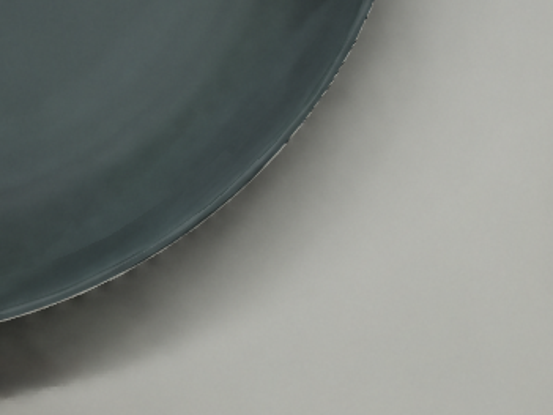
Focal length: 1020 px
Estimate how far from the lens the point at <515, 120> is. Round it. Roughly 27 centimetres from the viewpoint.
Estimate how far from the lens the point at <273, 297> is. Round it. Roughly 26 centimetres from the viewpoint.
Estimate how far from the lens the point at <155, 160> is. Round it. Roughly 26 centimetres from the viewpoint.
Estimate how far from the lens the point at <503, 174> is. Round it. Roughly 26 centimetres from the viewpoint.
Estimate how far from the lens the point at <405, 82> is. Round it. Roughly 27 centimetres from the viewpoint.
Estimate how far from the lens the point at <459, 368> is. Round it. Roughly 25 centimetres from the viewpoint.
